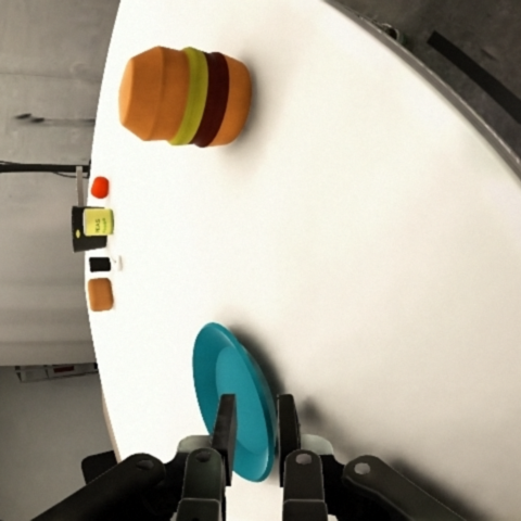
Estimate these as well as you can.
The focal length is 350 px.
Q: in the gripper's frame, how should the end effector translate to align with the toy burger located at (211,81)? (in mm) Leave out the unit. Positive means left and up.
(22, 147)

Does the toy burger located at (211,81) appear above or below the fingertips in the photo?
above

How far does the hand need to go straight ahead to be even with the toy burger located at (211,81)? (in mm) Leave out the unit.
34

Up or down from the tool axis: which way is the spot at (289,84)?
up

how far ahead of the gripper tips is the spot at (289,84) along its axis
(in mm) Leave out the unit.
24

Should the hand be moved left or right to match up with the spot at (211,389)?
left

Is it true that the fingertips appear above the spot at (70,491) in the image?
yes

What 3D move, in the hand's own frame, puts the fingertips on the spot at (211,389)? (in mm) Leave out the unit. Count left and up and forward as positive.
(34, -34, 70)

